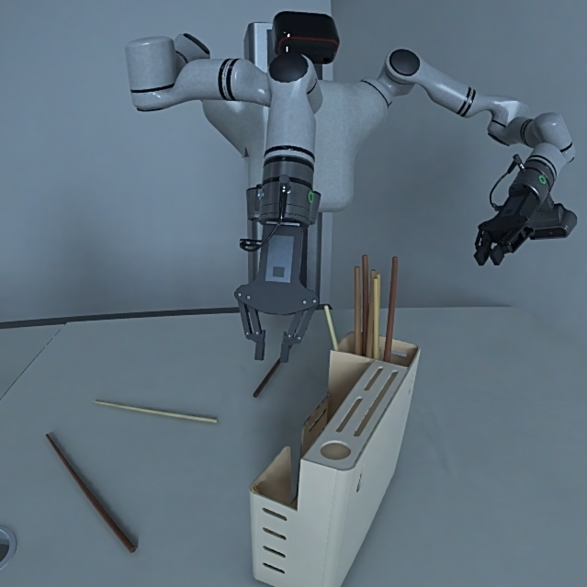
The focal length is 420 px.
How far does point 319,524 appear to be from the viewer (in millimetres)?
242

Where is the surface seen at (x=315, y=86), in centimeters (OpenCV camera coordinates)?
(3.1, -25.1, 46.5)

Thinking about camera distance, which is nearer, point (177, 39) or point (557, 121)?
point (557, 121)

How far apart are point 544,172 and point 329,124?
39.0 cm

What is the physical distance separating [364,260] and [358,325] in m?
0.059

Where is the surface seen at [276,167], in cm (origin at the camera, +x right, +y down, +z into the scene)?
(-1.7, -13.7, 43.8)

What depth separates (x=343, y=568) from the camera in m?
0.277

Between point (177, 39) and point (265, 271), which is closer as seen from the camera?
point (265, 271)

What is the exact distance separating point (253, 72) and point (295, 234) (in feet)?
0.753

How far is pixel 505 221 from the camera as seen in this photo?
20.87 inches

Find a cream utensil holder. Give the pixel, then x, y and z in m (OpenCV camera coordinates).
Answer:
(343, 485), at (0.031, 0.112, 0.227)

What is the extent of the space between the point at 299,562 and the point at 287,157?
0.387 metres

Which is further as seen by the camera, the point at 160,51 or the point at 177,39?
the point at 177,39

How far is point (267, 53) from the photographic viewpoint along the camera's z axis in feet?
2.752

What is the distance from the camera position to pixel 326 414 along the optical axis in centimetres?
39.7

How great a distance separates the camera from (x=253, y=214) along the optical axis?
538mm

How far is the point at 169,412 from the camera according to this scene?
21.38 inches

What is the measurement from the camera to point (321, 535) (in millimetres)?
244
